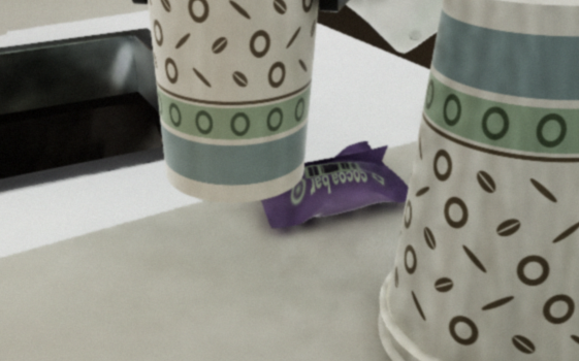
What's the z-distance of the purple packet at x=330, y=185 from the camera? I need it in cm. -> About 34.9 centimetres.
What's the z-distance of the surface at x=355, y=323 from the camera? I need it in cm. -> About 28.2 centimetres.
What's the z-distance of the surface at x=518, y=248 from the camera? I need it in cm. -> About 21.8 centimetres.
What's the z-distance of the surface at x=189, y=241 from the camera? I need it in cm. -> About 33.8 centimetres.
